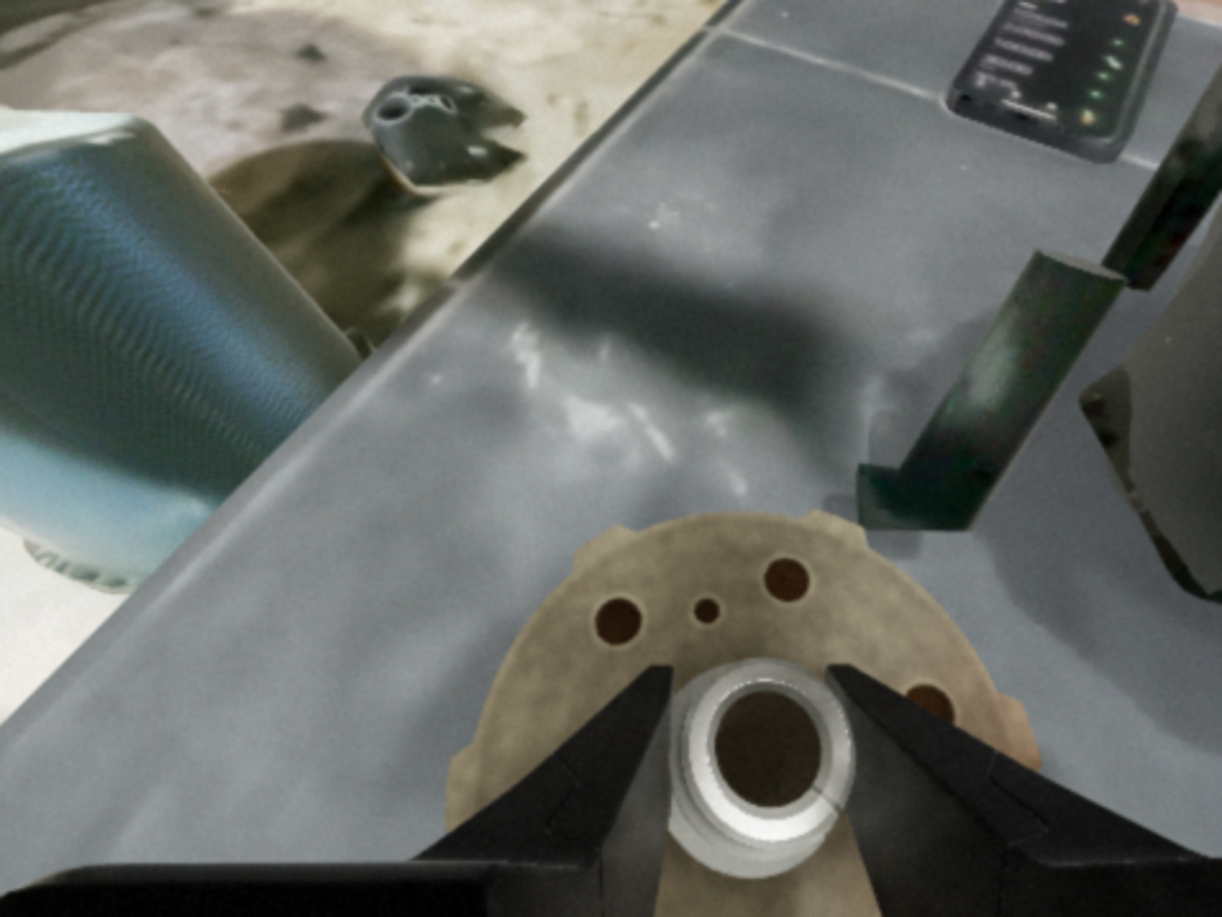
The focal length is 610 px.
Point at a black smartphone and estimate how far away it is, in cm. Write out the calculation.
Position in the image: (1107, 49)
Edge pixels: (986, 29), (1149, 88)
Apparent size = √((1149 − 986)² + (88 − 29)²) = 173 px
Actual size ≈ 7.8 cm
Depth = focal length × actual size ÷ apparent size = 610 × 7.8 ÷ 173 = 27.5 cm
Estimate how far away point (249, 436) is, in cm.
27.1
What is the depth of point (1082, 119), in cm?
25.8
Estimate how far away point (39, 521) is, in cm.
24.9
